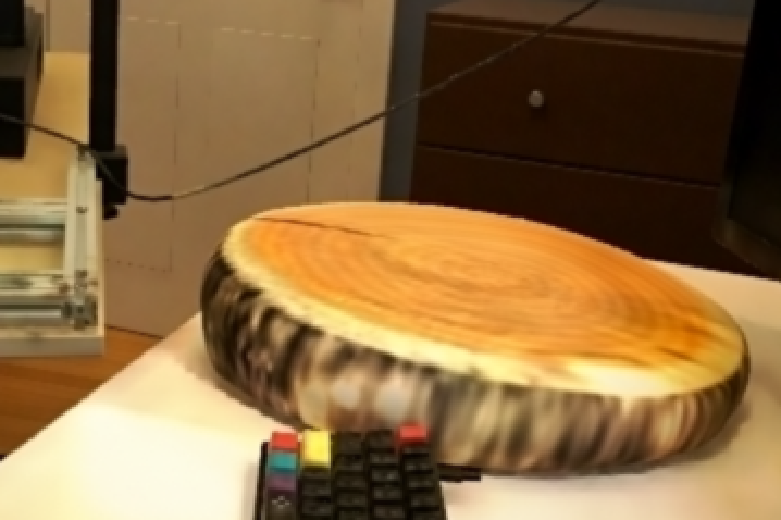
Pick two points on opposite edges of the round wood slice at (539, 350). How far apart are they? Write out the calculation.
Physical size ~ 37.9 cm
Endpoints: (200, 294), (746, 385)
Apparent size = sqrt((746 - 200)**2 + (385 - 294)**2) = 554 px
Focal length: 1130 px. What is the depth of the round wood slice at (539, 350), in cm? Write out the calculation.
Distance = focal length * physical size / apparent size = 1130 * 37.9 / 554 = 77.3 cm
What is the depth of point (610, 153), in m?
1.792
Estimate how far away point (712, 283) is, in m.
1.096
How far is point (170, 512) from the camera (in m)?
0.641
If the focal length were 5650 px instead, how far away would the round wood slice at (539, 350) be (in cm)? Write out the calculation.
Distance = focal length * physical size / apparent size = 5650 * 37.9 / 554 = 386.5 cm
